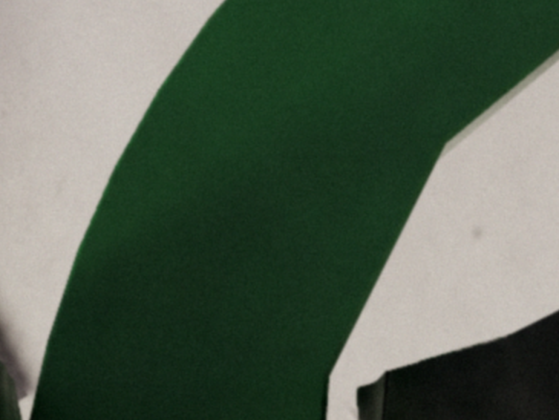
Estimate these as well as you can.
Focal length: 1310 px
depth from camera for the spot at (x=380, y=135)
Answer in centimeters. Number only.
8.7
depth of the spot at (x=150, y=207)
Answer in centimeters. Number only.
8.5
distance from camera to the spot at (x=241, y=103) in centimeters? Number only.
8.7
Is the spot at (x=510, y=167) further away from the camera than the spot at (x=112, y=200)?
Yes
Based on this photo, what's the distance between the spot at (x=150, y=207) and the spot at (x=380, y=135) in centimeters? Number only.
1.6
Is the spot at (x=492, y=316) out past 10 centimetres from the camera?
Yes
